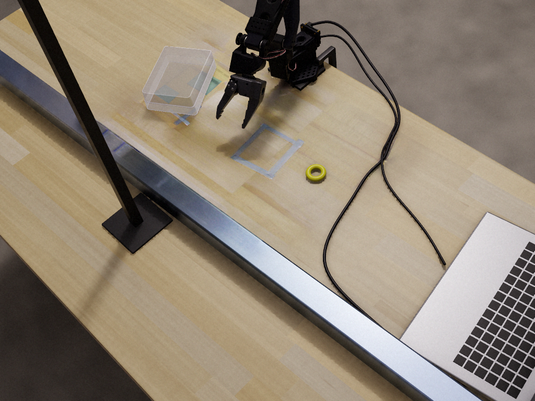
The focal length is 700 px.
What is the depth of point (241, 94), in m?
1.336
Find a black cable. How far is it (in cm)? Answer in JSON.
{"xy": [339, 216], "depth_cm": 128.0}
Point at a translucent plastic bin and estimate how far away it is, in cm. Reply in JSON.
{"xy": [190, 80], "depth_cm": 147.1}
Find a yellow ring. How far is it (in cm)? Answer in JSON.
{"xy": [320, 176], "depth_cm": 133.4}
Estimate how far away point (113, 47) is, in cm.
164.7
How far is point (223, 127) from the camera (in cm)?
145.4
